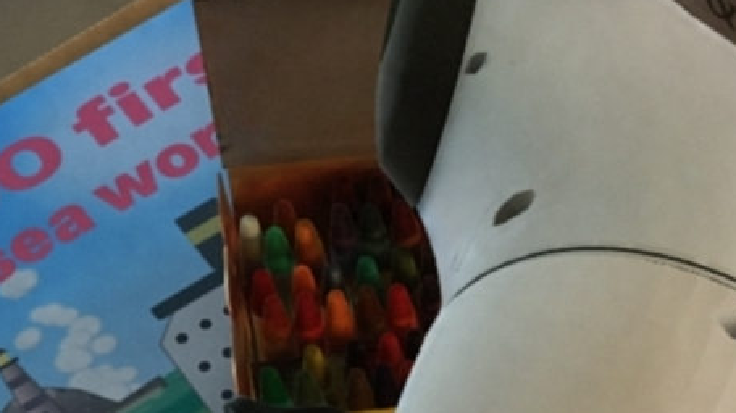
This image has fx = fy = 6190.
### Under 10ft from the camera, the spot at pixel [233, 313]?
Yes

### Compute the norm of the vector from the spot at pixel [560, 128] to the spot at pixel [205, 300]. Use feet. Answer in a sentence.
From the spot at pixel [560, 128] to the spot at pixel [205, 300] it is 1.3ft.

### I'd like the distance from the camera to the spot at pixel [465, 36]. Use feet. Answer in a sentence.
Looking through the camera, the spot at pixel [465, 36] is about 4.6ft away.

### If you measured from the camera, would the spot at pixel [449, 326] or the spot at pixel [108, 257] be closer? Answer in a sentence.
Of the two, the spot at pixel [449, 326] and the spot at pixel [108, 257], the one nearest the camera is the spot at pixel [449, 326].

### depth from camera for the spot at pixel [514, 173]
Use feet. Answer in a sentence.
Measured from the camera, the spot at pixel [514, 173] is 4.5ft away.

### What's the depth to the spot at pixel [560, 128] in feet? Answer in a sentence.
The spot at pixel [560, 128] is at a depth of 4.5ft.

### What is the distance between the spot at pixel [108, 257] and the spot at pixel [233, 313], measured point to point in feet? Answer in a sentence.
The direct distance between the spot at pixel [108, 257] and the spot at pixel [233, 313] works out to 0.5ft.

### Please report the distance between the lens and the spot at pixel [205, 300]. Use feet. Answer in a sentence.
Seen from the camera, the spot at pixel [205, 300] lies at a depth of 5.8ft.

